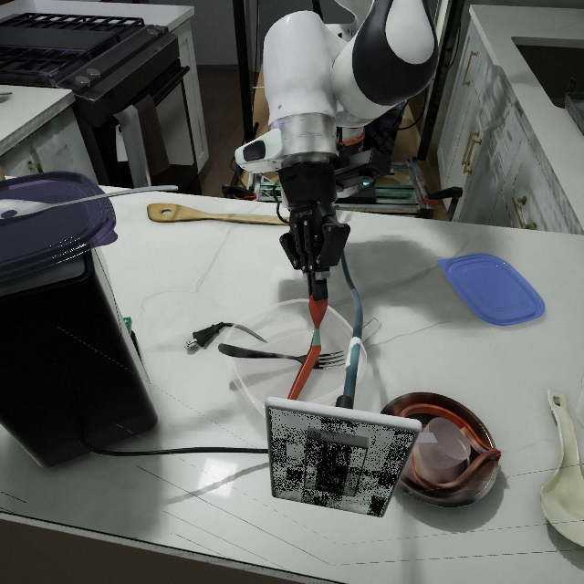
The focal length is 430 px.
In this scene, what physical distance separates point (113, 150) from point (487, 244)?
128.8 cm

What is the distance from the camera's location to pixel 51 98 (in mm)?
1292

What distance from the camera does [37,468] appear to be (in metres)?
0.496

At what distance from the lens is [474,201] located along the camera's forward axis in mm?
1710

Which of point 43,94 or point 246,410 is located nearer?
point 246,410

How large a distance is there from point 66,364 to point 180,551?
224 millimetres

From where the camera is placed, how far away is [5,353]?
0.363 m

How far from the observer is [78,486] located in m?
0.482

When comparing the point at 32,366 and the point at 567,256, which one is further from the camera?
the point at 567,256

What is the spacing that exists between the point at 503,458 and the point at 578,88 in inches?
78.60

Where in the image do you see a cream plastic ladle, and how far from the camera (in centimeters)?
(554, 496), 46.9 centimeters

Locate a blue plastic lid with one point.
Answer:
[483,286]

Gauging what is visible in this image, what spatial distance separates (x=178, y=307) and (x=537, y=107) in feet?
3.913

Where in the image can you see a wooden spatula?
[158, 215]

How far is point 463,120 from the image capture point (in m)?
2.086

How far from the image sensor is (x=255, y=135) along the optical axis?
148.3cm

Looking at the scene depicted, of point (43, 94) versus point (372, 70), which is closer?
point (372, 70)

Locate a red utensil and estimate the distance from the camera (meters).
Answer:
[322,306], 0.578 meters

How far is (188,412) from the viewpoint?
1.796 ft

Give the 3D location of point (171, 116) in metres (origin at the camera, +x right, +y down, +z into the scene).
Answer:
(-0.541, -0.786, 1.937)

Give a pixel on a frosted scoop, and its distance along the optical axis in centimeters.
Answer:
(453, 448), 50.3 centimeters

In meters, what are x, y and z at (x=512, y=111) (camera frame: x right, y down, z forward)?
(0.701, -0.573, 1.377)

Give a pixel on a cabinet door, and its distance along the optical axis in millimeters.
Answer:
(481, 183), 1637 millimeters
